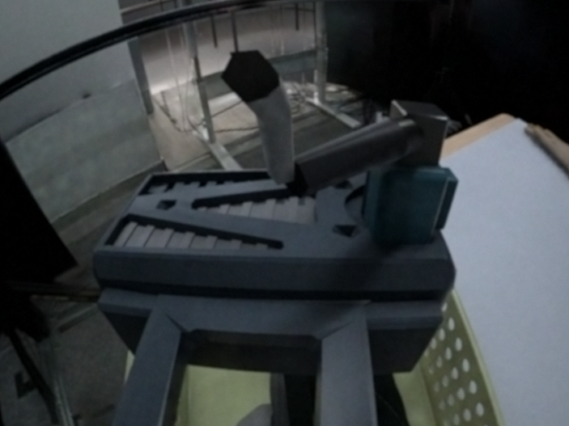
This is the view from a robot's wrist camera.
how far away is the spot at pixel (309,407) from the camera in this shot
The spot at pixel (309,407) sits about 0.116m away.

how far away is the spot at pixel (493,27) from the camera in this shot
The spot at pixel (493,27) sits about 0.999m away.

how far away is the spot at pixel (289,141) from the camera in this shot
The spot at pixel (289,141) sits about 0.024m away.

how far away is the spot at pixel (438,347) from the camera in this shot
The spot at pixel (438,347) sits about 0.186m away.

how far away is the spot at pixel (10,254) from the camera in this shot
The spot at pixel (10,254) sits about 0.740m away.

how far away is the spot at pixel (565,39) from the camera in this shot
The spot at pixel (565,39) sits about 0.754m away.

